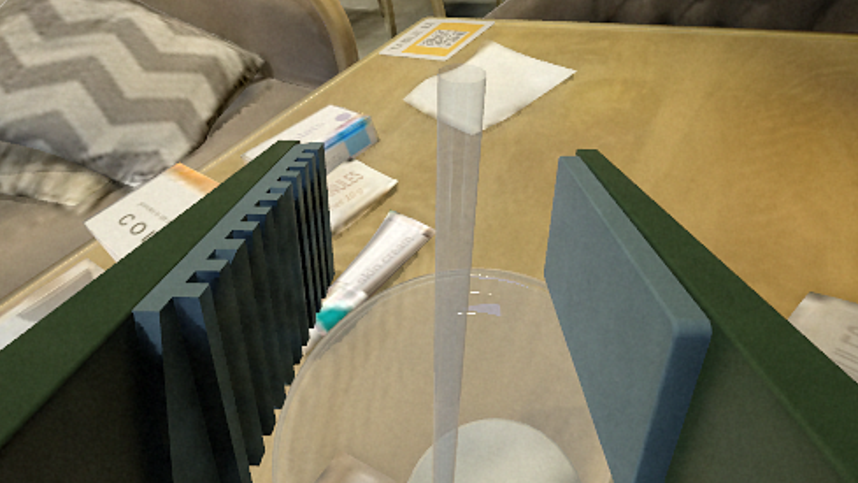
Give me the depth of the flat white rectangle at (518, 76).
Answer:
47.3 cm.
How far to go forward till I'm level with the surface at (171, 213)?
Answer:
22.0 cm.
Based on this wrist cam shot, is the flat white rectangle at (518, 76) left of where the TCP is now? True or false?
Answer:
False.
remaining fingertip advance to the surface at (506, 72)?
Answer:
42.4 cm.
For the surface at (506, 72), what's the left/right correction for the gripper?
Answer:
Right 5.9 cm.
Lateral shift needed to align the end effector with the surface at (171, 213)?
Answer:
Left 17.7 cm.
